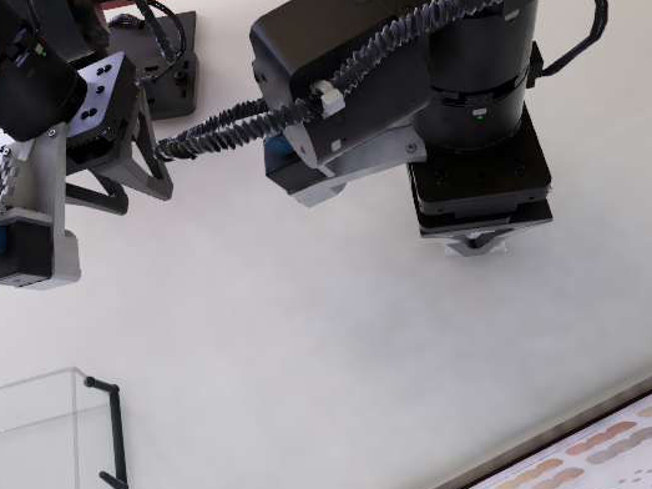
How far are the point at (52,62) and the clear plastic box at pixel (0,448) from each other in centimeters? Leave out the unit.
28.0
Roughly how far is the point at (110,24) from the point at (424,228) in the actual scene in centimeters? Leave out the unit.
43.4
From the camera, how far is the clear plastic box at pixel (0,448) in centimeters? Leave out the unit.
46.9
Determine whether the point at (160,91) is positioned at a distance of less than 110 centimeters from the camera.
Yes.
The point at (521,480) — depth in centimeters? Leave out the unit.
37.4
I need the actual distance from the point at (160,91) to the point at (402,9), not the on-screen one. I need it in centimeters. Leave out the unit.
37.1
